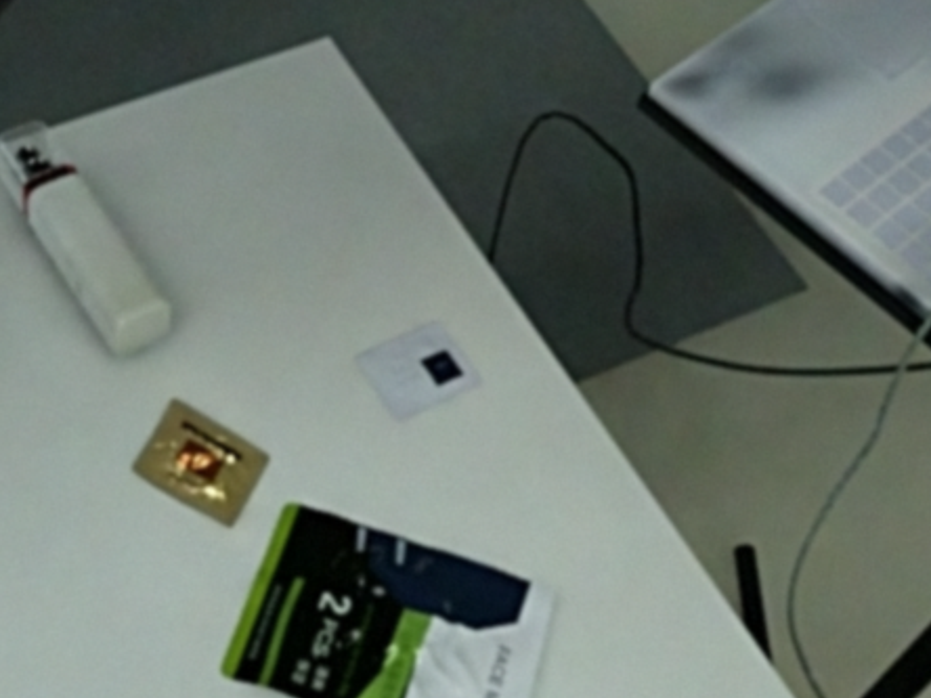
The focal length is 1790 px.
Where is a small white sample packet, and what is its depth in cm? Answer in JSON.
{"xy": [414, 388], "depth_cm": 108.3}
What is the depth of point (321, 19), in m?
2.263
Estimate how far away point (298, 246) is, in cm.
113.7
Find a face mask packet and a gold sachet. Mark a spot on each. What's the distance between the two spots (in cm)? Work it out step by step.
Face mask packet: pixel (340, 592), depth ≈ 100.3 cm
Gold sachet: pixel (204, 483), depth ≈ 103.3 cm
Difference across the image ≈ 9.8 cm
Depth difference = 103.3 − 100.3 = 3.0 cm
Distance = √(difference across the image² + depth difference²) = √(9.8² + 3.0²) = 10.2 cm
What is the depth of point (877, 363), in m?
2.058
